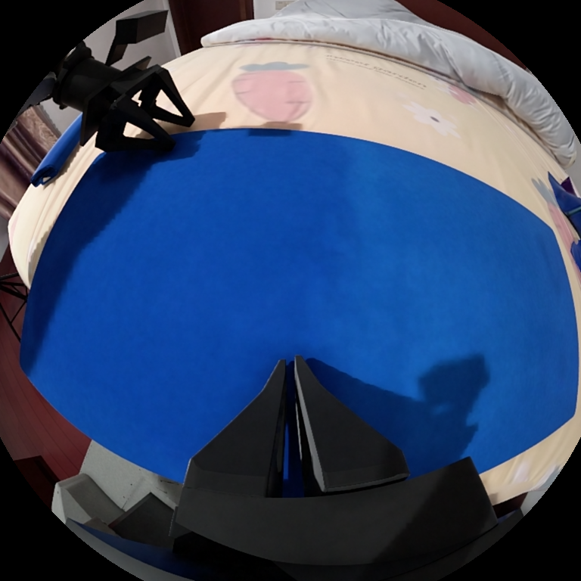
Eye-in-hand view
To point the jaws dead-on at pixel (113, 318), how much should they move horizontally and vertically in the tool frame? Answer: 121 mm to the left, 15 mm up.
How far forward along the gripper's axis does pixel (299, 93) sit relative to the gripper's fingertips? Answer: 239 mm.
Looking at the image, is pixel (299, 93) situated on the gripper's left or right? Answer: Right.
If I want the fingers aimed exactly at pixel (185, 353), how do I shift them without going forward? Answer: 60 mm to the left, 1 mm up.
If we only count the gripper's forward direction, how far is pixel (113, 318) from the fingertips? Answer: 18 mm.
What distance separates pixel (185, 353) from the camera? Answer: 116 mm.
